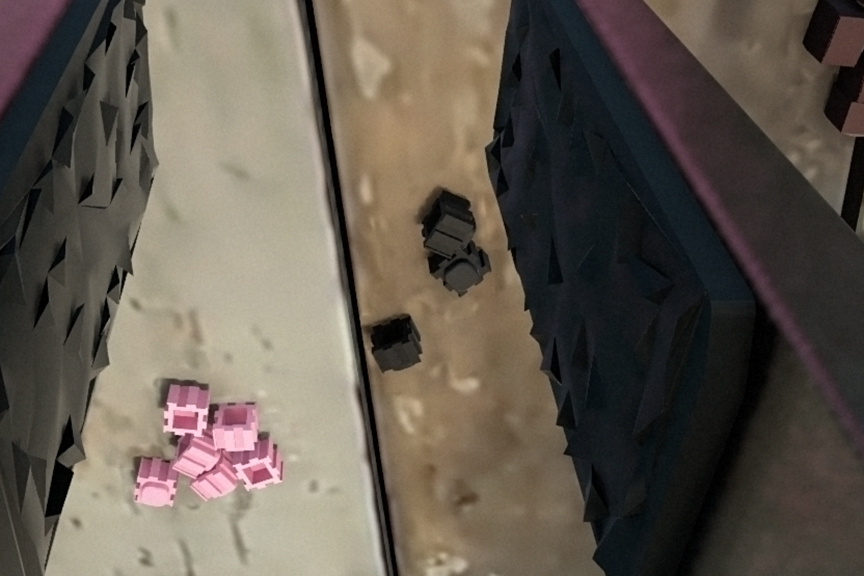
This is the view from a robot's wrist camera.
Operator: The distance from the gripper fingertips to the black block at (457,220) is what?
Robot: 8 centimetres
Operator: Tell me if the tool tip is pointed at point (815,72) with no more than 4.2 centimetres of miss.
Robot: no
Operator: gripper pushed 2.7 centimetres where it points... still short of the brown block at (838,108)?
Robot: yes
Operator: would 2 centimetres of forward travel leave the gripper short of the pink block at (238,437)
Robot: yes
